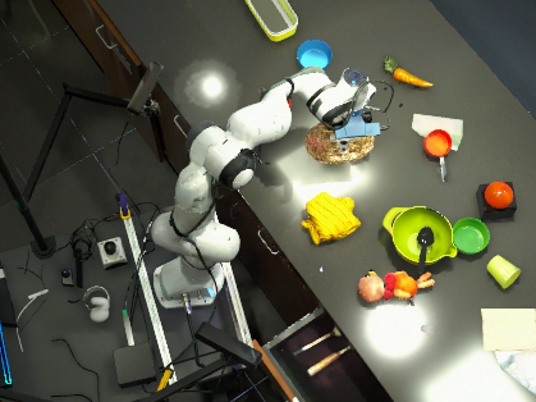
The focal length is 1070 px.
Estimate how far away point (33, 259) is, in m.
3.430
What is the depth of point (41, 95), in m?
4.623
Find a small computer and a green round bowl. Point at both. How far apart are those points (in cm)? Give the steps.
Small computer: at (140, 356), depth ~ 324.4 cm
Green round bowl: at (476, 238), depth ~ 338.2 cm
Difference in the image plane ~ 110.1 cm
Depth difference = 338.2 - 324.4 = 13.8 cm
Straight-line distance = sqrt(difference in the image plane**2 + depth difference**2) = sqrt(110.1**2 + 13.8**2) = 111.0 cm
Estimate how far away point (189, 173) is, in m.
2.835
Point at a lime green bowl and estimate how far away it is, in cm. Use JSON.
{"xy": [409, 215], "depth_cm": 336.5}
